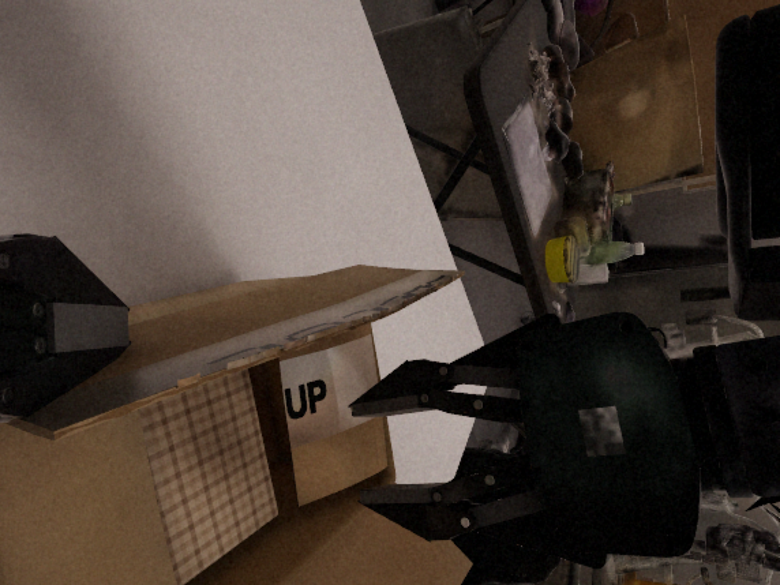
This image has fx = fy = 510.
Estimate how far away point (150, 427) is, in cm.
23.4
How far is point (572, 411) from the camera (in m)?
0.18
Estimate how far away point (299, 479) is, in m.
0.30
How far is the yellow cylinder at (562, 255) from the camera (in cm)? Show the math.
Physical size: about 10.7 cm
Edges: (562, 237), (562, 282)
Size in the image = 282 - 237 = 45 px
Distance = focal length * physical size / size in the image = 510 * 10.7 / 45 = 121.3 cm
